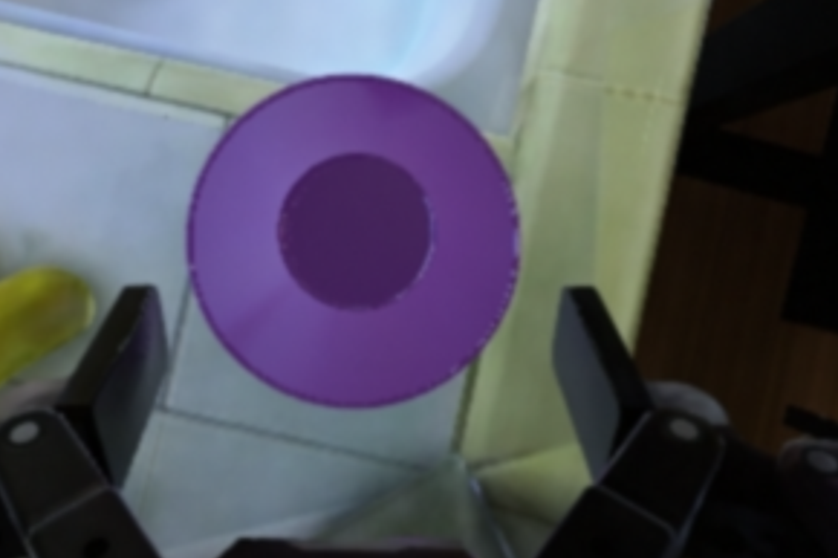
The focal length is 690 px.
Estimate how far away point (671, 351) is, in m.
1.19
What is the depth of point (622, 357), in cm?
12.4
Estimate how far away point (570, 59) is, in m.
0.26
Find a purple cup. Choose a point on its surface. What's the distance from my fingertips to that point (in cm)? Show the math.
Where the fingertips would meet: at (362, 287), depth ≈ 16.2 cm
Purple cup: at (351, 296), depth ≈ 23.8 cm
Ahead = object depth - fingertip depth = 23.8 - 16.2 = 7.6 cm
Right of the fingertips ≈ -0.5 cm
Down from the fingertips ≈ 1.0 cm
Straight-line distance = √(ahead² + right² + down²) = √(7.6² + (-0.5)² + 1.0²) = 7.7 cm
